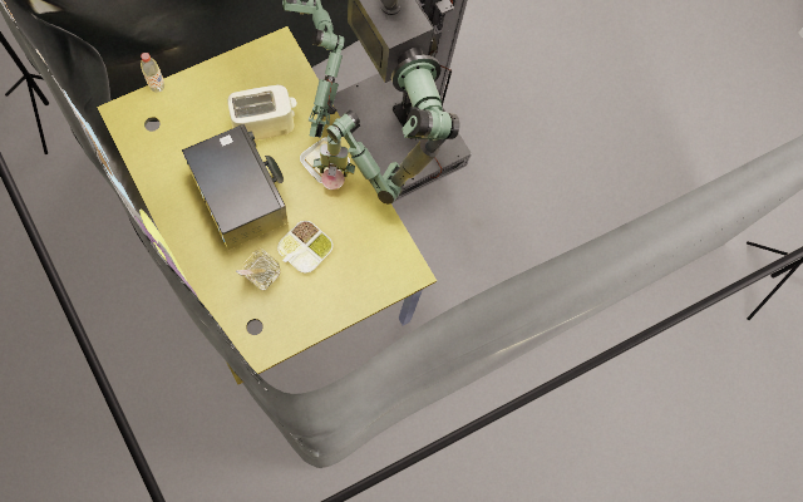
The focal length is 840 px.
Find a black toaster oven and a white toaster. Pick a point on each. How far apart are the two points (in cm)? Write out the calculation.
Black toaster oven: pixel (226, 162), depth ≈ 293.3 cm
White toaster: pixel (252, 109), depth ≈ 307.5 cm
Gap in the image plane ≈ 21.9 cm
Depth gap = 307.5 − 293.3 = 14.2 cm
Straight-line distance = √(gap in the image plane² + depth gap²) = √(21.9² + 14.2²) = 26.1 cm
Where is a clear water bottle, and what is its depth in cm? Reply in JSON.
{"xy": [152, 82], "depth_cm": 311.8}
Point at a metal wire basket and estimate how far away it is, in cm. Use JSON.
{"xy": [274, 272], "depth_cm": 301.0}
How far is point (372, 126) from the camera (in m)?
3.654
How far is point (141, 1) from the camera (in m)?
3.091
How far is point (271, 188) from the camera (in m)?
2.916
